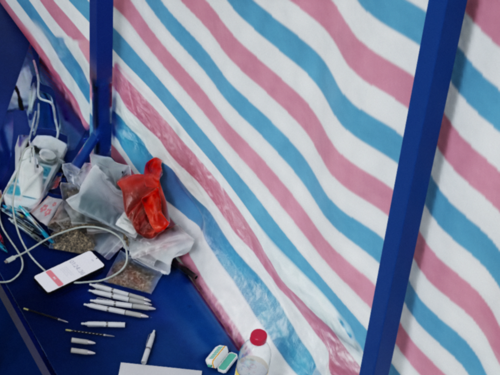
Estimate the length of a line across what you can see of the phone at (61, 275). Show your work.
True span ~ 15.8 cm
Edges: (39, 286), (98, 258)
Apparent span = sqrt((98 - 39)**2 + (286 - 258)**2) = 65 px
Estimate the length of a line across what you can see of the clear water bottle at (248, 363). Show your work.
True span ~ 6.3 cm
Edges: (237, 361), (268, 368)
Apparent span = sqrt((268 - 237)**2 + (368 - 361)**2) = 32 px
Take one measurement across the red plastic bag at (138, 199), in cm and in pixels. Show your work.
True span ~ 10.1 cm
Edges: (123, 201), (164, 196)
Apparent span = sqrt((164 - 123)**2 + (201 - 196)**2) = 41 px
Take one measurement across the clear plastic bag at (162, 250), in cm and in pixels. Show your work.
True span ~ 14.4 cm
Edges: (131, 257), (192, 245)
Apparent span = sqrt((192 - 131)**2 + (257 - 245)**2) = 62 px
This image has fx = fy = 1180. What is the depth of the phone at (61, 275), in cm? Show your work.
Depth = focal length * true span / apparent span = 1180 * 15.8 / 65 = 286.8 cm
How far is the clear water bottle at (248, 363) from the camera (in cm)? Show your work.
Depth = focal length * true span / apparent span = 1180 * 6.3 / 32 = 232.3 cm
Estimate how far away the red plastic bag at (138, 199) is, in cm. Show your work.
Depth = focal length * true span / apparent span = 1180 * 10.1 / 41 = 290.7 cm
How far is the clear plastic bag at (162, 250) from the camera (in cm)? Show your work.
Depth = focal length * true span / apparent span = 1180 * 14.4 / 62 = 274.1 cm
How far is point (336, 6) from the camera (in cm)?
189.9
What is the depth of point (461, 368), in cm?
187.2
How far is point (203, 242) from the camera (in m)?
2.739
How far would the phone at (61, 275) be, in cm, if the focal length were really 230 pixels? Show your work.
Depth = focal length * true span / apparent span = 230 * 15.8 / 65 = 55.9 cm
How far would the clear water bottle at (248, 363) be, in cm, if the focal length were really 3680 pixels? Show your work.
Depth = focal length * true span / apparent span = 3680 * 6.3 / 32 = 724.5 cm
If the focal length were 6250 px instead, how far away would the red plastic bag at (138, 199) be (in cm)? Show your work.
Depth = focal length * true span / apparent span = 6250 * 10.1 / 41 = 1539.6 cm
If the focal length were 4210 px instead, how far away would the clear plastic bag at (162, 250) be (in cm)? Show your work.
Depth = focal length * true span / apparent span = 4210 * 14.4 / 62 = 977.8 cm
